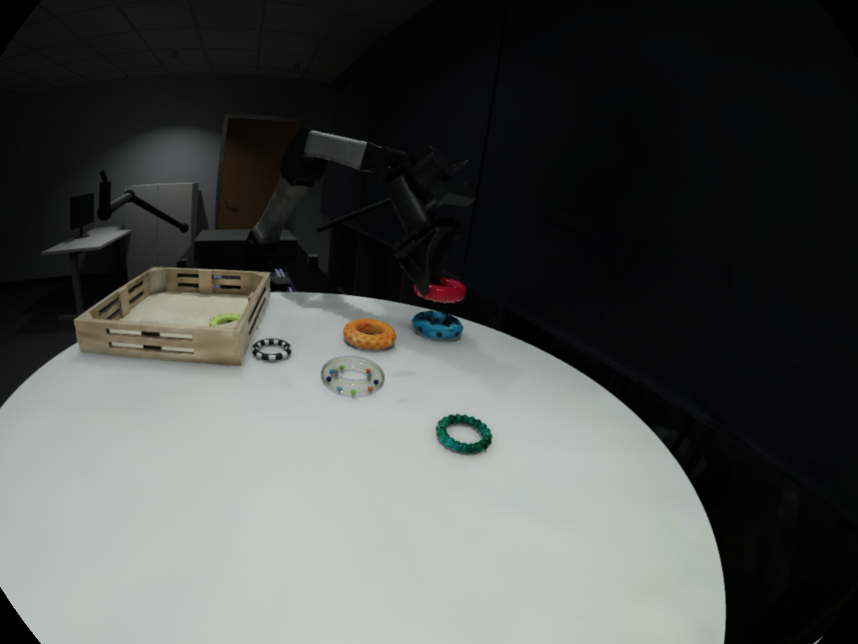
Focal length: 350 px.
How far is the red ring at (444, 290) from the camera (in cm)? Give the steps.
Real size ≈ 9.2 cm
Opposite edges: (413, 290), (465, 290)
Size in the image = 465 - 413 = 52 px
Distance from the camera = focal length × real size / size in the image = 350 × 9.2 / 52 = 61.9 cm
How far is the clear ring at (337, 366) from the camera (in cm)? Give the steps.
Real size ≈ 8.1 cm
Opposite edges: (321, 376), (384, 376)
Size in the image = 384 - 321 = 63 px
Distance from the camera = focal length × real size / size in the image = 350 × 8.1 / 63 = 45.0 cm
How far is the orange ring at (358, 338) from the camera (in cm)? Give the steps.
Real size ≈ 8.6 cm
Opposite edges: (343, 334), (396, 334)
Size in the image = 396 - 343 = 53 px
Distance from the camera = focal length × real size / size in the image = 350 × 8.6 / 53 = 56.8 cm
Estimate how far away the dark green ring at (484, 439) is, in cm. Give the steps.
Real size ≈ 6.3 cm
Opposite edges: (437, 426), (491, 442)
Size in the image = √((491 - 437)² + (442 - 426)²) = 56 px
Distance from the camera = focal length × real size / size in the image = 350 × 6.3 / 56 = 39.4 cm
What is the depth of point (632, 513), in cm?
28.1
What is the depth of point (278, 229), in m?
0.81
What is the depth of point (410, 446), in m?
0.35
